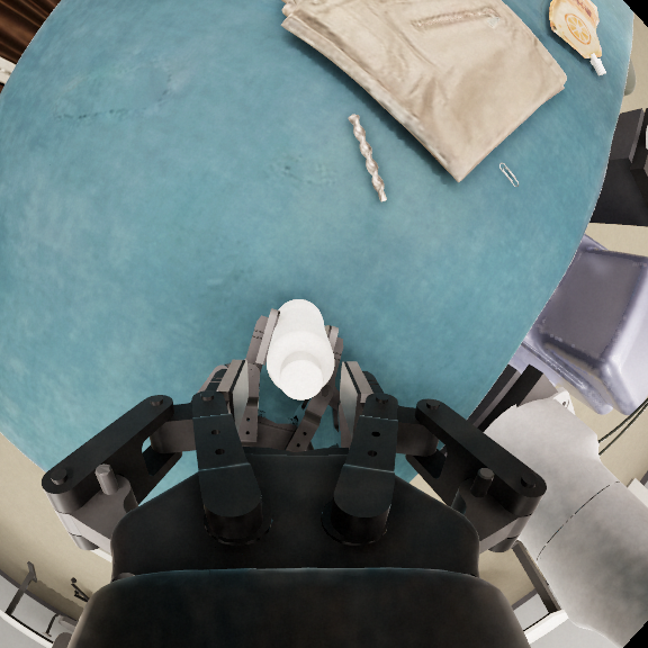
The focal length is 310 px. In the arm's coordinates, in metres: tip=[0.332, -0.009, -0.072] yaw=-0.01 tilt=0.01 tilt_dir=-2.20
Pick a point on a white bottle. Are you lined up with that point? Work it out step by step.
White bottle: pixel (307, 333)
Spot straight below the gripper: (294, 365)
Error right in the picture ≈ 0.007 m
Error up in the picture ≈ 0.020 m
Picture right, in the arm's axes = (cos(yaw), sin(yaw)) = (cos(-0.01), sin(-0.01)) = (1.000, -0.010)
Picture up, in the arm's axes = (-sin(yaw), cos(yaw)) = (0.010, 1.000)
Move = error right × picture right + error up × picture up = 0.007 × (1.000, -0.010) + 0.020 × (0.010, 1.000) = (0.007, 0.020) m
New position = tip + move = (0.332, -0.009) + (0.007, 0.020) = (0.339, 0.011) m
Length of the move = √(0.007² + 0.020²) = 0.021 m
Lined up (within 0.02 m)? 0.021 ≥ 0.02, so no
